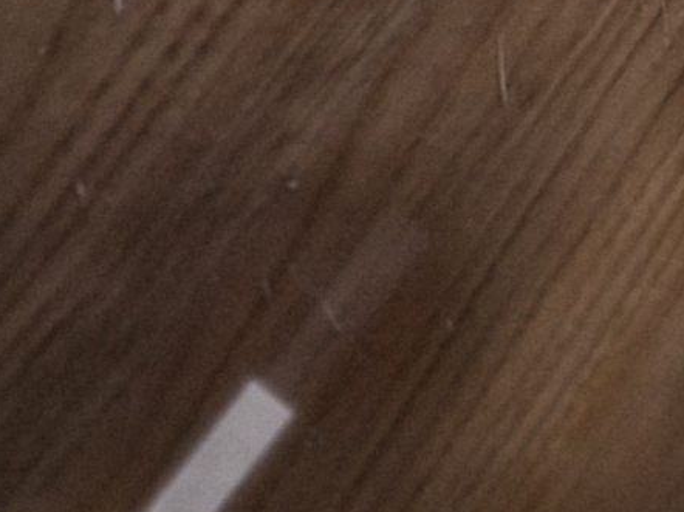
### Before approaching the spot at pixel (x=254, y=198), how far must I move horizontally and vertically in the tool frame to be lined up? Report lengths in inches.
Left 1.1 in, down 1.3 in.

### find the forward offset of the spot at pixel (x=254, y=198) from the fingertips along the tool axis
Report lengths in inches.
5.2 in.

